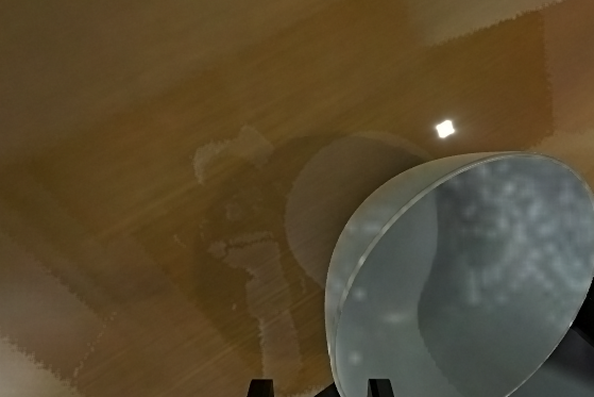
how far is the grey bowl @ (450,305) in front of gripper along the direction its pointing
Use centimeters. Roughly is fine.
About 11 cm
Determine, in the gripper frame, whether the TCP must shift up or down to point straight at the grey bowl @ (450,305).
Down
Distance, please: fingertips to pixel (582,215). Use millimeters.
About 177 mm
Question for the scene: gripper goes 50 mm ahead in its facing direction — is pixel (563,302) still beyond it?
Yes
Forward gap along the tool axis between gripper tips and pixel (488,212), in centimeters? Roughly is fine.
About 11 cm
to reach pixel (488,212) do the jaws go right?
Yes
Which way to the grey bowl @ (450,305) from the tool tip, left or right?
Right
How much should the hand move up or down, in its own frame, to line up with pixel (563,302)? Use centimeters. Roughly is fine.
Down 2 cm
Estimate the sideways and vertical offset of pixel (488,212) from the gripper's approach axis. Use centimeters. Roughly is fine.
Right 13 cm and up 3 cm
